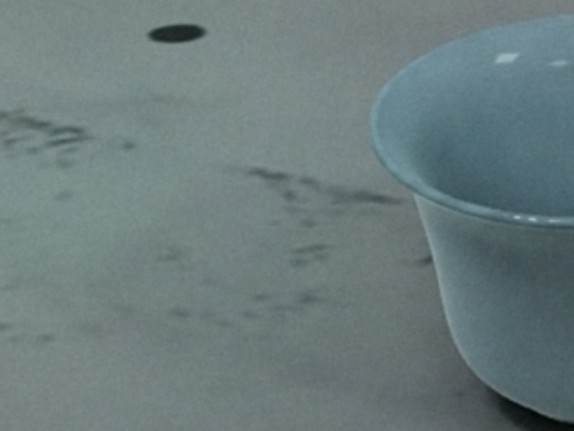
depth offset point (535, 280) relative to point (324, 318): -2.2 in.
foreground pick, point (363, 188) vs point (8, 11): Point (363, 188).
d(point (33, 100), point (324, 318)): 3.6 in.
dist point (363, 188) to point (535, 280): 3.5 in.
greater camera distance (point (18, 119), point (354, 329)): Point (18, 119).
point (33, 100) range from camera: 18.9 in.
